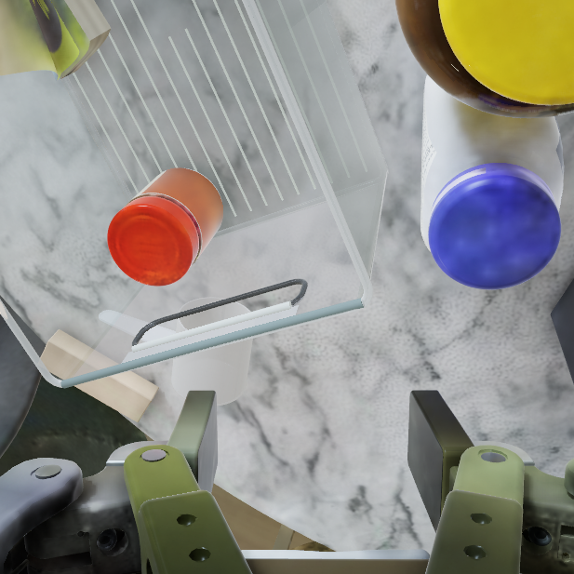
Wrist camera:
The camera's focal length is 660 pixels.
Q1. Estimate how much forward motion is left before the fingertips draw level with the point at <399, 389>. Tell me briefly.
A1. About 21.8 cm.

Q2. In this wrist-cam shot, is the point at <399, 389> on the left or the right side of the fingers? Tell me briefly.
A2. Right, that's it.

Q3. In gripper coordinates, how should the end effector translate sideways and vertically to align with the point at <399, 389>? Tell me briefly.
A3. It's 6.2 cm to the right and 7.4 cm down.

